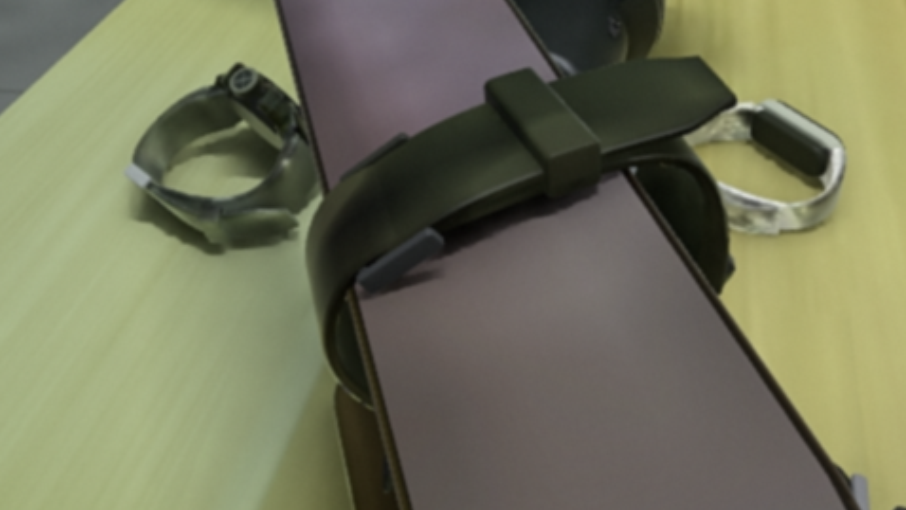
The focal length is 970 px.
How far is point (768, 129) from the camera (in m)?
0.403
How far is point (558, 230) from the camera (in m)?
0.143
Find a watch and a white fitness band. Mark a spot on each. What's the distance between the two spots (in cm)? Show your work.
Watch: at (258, 103), depth ≈ 38.7 cm
White fitness band: at (761, 120), depth ≈ 40.5 cm
Gap across the image ≈ 20.6 cm
Depth gap = 40.5 - 38.7 = 1.8 cm
Distance = √(gap across the image² + depth gap²) = √(20.6² + 1.8²) = 20.7 cm
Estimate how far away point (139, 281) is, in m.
0.363
